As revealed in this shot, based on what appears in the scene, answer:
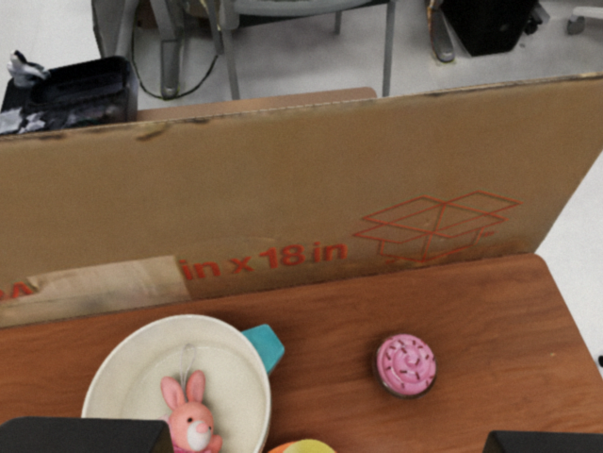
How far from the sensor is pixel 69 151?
0.28 m

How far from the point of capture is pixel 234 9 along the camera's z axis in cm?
101.5

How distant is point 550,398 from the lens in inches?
13.39

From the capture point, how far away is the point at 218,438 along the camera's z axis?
0.30 meters

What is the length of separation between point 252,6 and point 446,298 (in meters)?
0.90

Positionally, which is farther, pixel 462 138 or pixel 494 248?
pixel 494 248

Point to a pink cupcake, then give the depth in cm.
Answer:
[407, 375], 30.5 cm

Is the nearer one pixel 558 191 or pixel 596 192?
pixel 558 191

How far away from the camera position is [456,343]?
36.3 centimetres

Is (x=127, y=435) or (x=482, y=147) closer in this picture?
(x=127, y=435)

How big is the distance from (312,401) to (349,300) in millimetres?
92

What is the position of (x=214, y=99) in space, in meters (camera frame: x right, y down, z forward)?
(-0.323, -0.472, 1.569)

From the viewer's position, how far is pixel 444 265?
1.314 ft

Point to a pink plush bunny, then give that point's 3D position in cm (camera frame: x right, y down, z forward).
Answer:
[183,428], at (-8.4, 14.3, 29.9)

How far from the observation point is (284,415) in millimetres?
334

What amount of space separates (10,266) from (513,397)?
43.1cm

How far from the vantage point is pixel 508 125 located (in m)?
0.32

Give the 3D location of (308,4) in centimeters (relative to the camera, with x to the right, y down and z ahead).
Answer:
(1.8, -54.4, 103.0)

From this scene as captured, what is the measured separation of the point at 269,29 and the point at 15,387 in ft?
5.67
